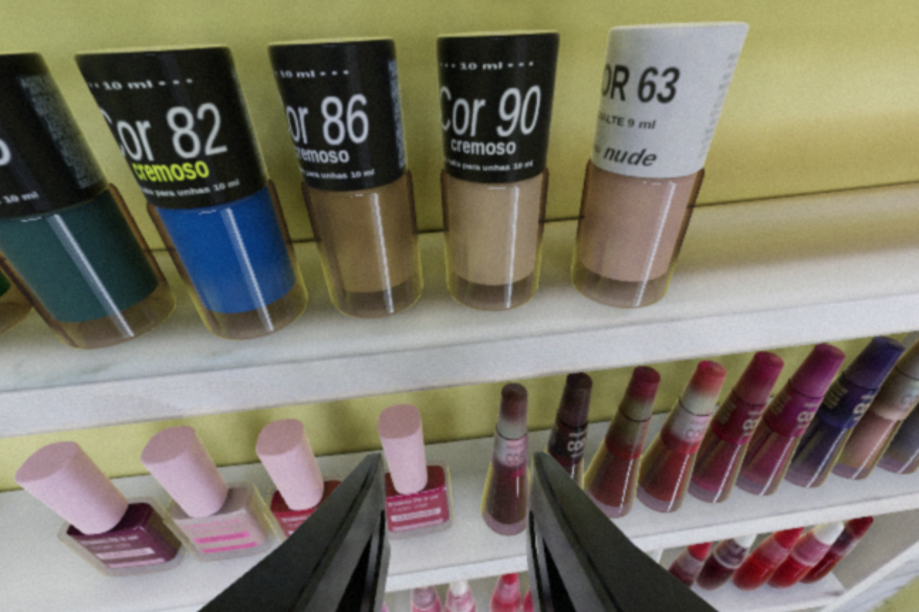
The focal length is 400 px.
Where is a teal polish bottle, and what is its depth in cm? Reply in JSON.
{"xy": [115, 291], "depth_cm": 10.3}
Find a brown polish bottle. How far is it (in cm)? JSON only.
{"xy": [378, 276], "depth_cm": 10.6}
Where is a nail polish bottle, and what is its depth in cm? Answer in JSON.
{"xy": [120, 536], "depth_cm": 16.9}
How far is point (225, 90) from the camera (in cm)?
8.2
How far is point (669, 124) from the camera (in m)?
0.085
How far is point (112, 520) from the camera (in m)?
0.168
